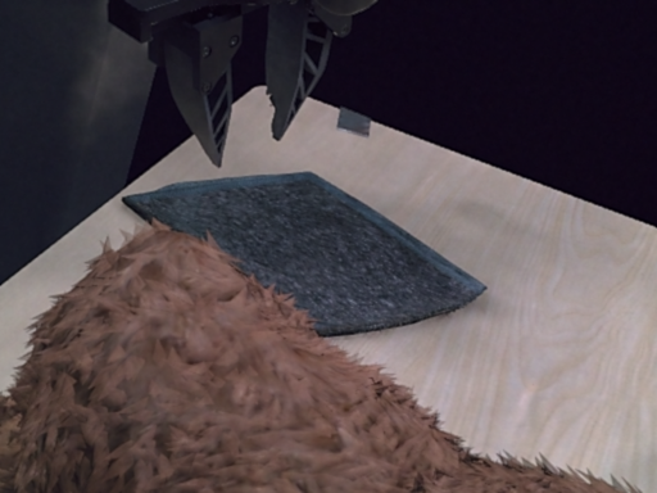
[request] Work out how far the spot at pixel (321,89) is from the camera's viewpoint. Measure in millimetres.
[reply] about 2059 millimetres
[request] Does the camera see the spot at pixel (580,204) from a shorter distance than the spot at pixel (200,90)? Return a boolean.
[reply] false
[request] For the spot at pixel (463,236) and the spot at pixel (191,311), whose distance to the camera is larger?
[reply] the spot at pixel (463,236)
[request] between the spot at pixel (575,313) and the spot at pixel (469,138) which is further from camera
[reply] the spot at pixel (469,138)
